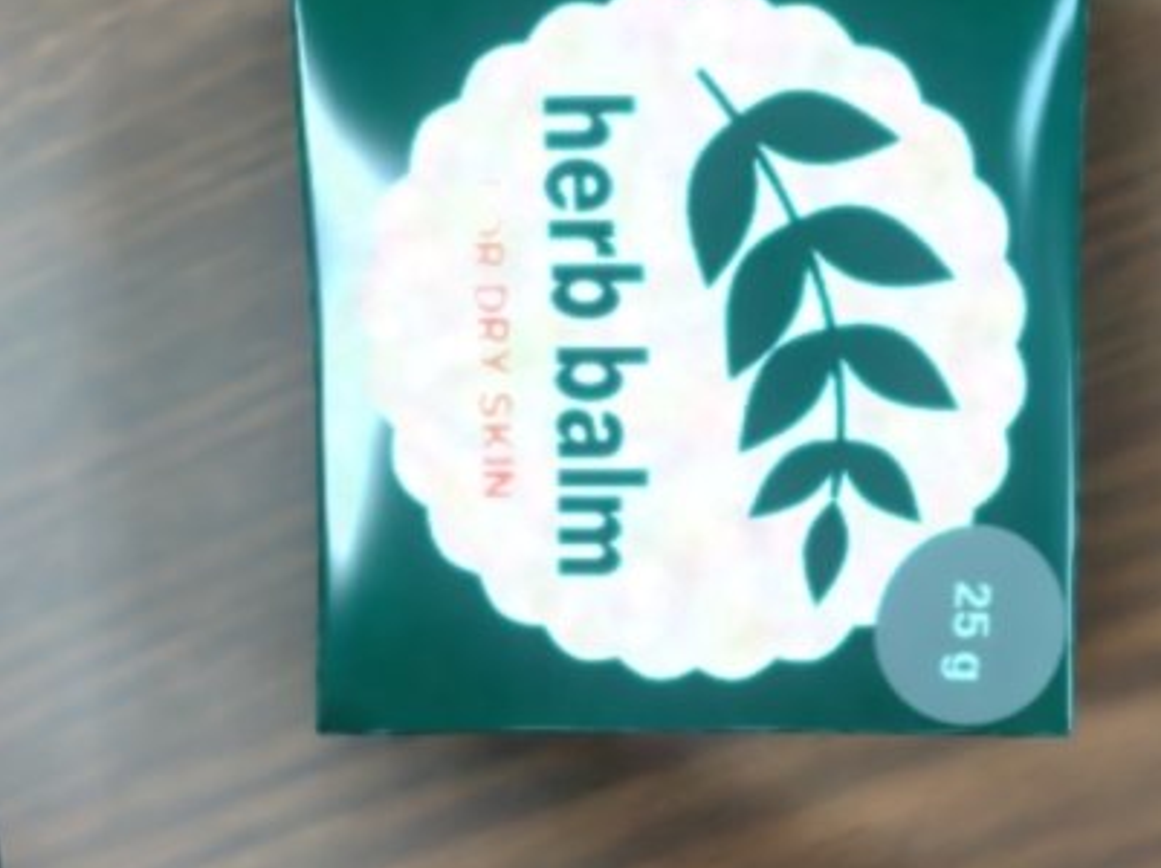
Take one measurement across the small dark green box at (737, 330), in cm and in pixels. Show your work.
Physical size ≈ 6.0 cm
Endpoints: (313, 328), (1079, 332)
Size in pixels = √((1079 - 313)² + (332 - 328)²) = 766 px
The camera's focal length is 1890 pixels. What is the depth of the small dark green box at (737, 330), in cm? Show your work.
Distance from the camera = focal length × physical size / size in pixels = 1890 × 6.0 / 766 = 14.8 cm
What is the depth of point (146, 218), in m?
0.173
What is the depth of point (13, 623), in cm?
17.7
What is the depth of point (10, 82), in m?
0.172
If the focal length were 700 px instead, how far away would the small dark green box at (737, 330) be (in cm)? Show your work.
Distance from the camera = focal length × physical size / size in pixels = 700 × 6.0 / 766 = 5.5 cm
